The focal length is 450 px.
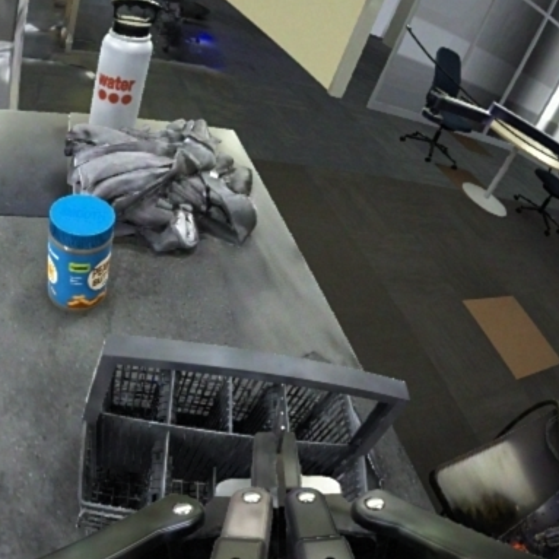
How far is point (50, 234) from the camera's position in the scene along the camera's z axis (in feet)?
1.428

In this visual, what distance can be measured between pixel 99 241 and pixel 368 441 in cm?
32.2

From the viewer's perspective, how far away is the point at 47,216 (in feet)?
1.978

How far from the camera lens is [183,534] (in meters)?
0.103

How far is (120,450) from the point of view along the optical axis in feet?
1.149

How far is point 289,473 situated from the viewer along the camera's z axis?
0.131 m

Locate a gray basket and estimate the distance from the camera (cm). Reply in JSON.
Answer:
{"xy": [209, 457], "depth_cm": 36.3}

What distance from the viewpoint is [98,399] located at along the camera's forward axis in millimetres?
278

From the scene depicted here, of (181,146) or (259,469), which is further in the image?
(181,146)

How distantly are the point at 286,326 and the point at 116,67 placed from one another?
50.9 cm

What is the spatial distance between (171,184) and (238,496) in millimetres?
587

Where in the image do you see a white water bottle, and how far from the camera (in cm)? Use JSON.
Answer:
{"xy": [132, 64], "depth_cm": 67.5}

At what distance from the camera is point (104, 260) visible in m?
0.470

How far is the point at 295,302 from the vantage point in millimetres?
654

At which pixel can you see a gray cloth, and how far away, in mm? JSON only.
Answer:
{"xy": [171, 186], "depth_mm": 644}

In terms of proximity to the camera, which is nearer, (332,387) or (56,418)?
(332,387)

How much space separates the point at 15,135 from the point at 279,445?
82.1cm

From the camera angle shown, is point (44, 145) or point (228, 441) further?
point (44, 145)

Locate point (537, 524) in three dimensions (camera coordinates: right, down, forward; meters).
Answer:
(0.395, 0.379, 0.547)

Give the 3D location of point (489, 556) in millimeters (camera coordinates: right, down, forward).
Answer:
(50, 66, 85)
